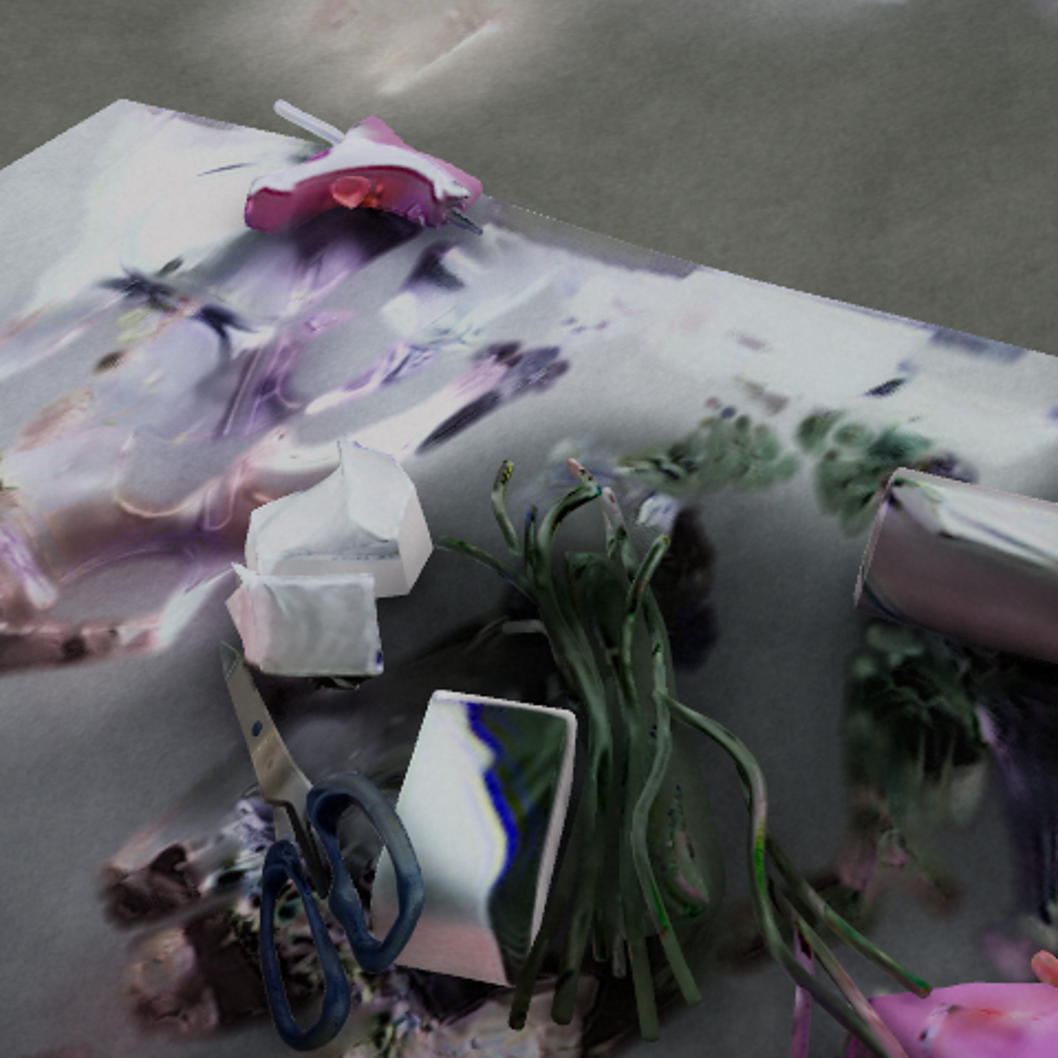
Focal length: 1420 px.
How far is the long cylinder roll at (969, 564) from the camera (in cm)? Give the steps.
Real size ≈ 5.7 cm
Endpoints: (953, 636), (987, 489)
Size in pixels = √((987 − 953)² + (636 − 489)²) = 151 px
Depth = focal length × real size ÷ size in pixels = 1420 × 5.7 ÷ 151 = 53.6 cm
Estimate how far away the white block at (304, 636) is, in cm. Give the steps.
Real size ≈ 3.7 cm
Endpoints: (301, 676), (309, 575)
Size in pixels = √((309 − 301)² + (676 − 575)²) = 101 px
Depth = focal length × real size ÷ size in pixels = 1420 × 3.7 ÷ 101 = 52.0 cm
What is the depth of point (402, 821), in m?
0.458
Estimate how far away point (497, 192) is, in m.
2.184
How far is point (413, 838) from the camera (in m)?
0.453
